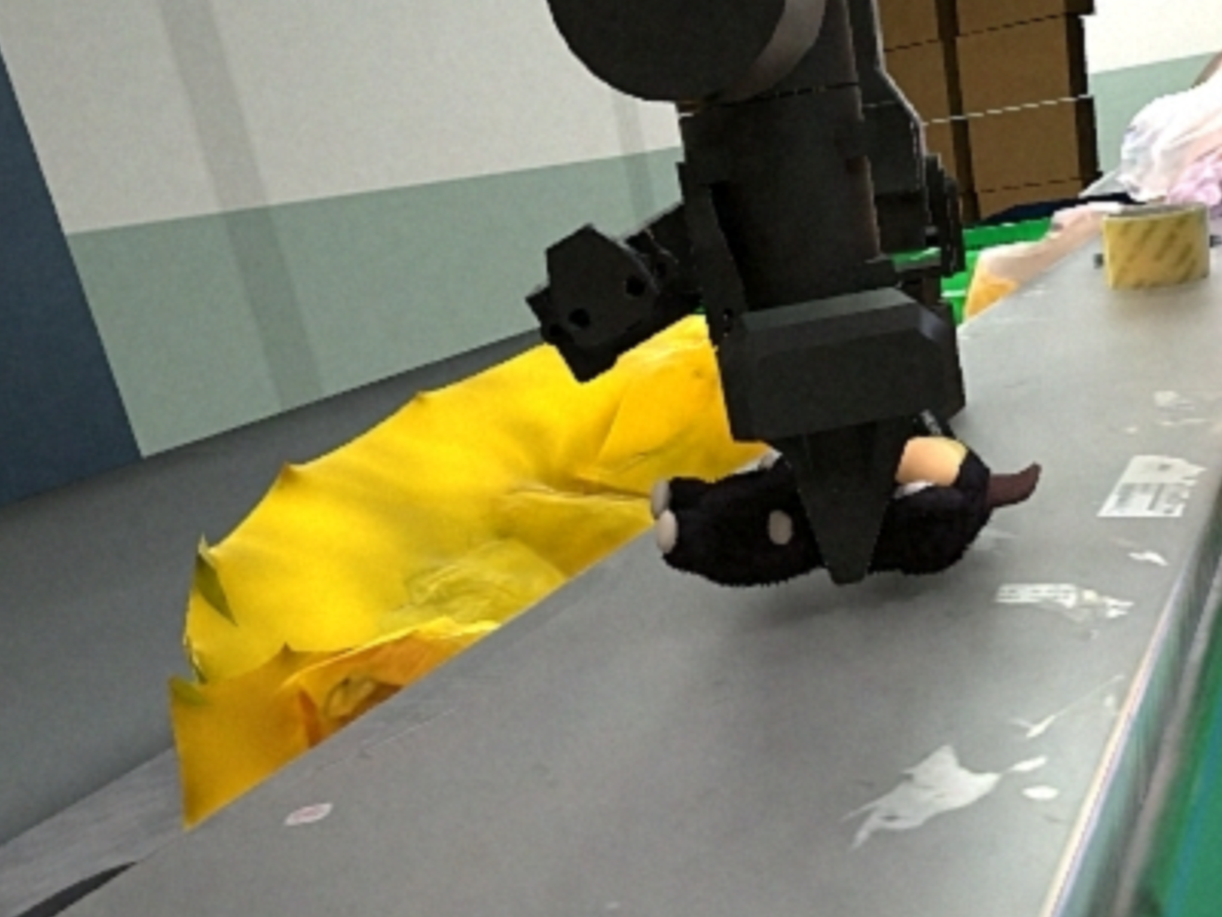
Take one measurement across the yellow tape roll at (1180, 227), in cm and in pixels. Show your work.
Real span ≈ 8.3 cm
Opposite edges: (1102, 246), (1209, 246)
Apparent span = 1209 - 1102 = 107 px
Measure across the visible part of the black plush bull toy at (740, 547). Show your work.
Real span ≈ 3.9 cm
Opposite edges: (724, 477), (749, 586)
Apparent span = √((749 - 724)² + (586 - 477)²) = 112 px
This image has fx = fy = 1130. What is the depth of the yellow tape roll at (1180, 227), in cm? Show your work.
Depth = focal length · real span / apparent span = 1130 · 8.3 / 107 = 87.7 cm
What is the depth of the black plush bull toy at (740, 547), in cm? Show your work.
Depth = focal length · real span / apparent span = 1130 · 3.9 / 112 = 39.3 cm
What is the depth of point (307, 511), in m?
1.081
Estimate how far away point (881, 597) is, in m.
0.397
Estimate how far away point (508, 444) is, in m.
1.271
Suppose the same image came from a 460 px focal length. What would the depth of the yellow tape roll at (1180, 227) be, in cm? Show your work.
Depth = focal length · real span / apparent span = 460 · 8.3 / 107 = 35.7 cm
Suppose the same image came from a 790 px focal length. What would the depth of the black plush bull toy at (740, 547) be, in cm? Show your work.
Depth = focal length · real span / apparent span = 790 · 3.9 / 112 = 27.5 cm
